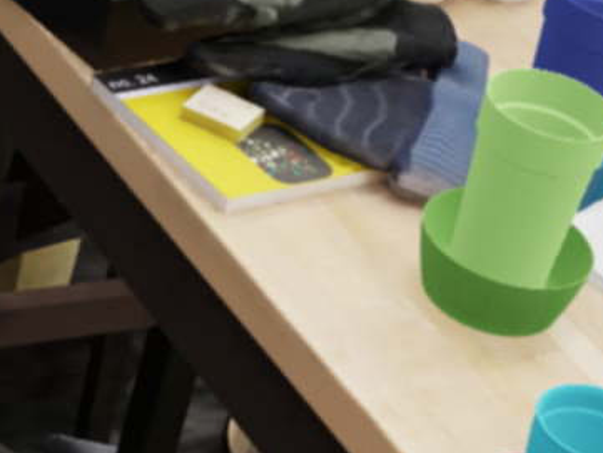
[INFO] distance from camera to point (276, 268): 1.78 m.
[INFO] depth to point (54, 346): 3.39 m.
[INFO] nearer to lens (point (129, 301) / the black gloves at pixel (298, 27)): The black gloves at pixel (298, 27).
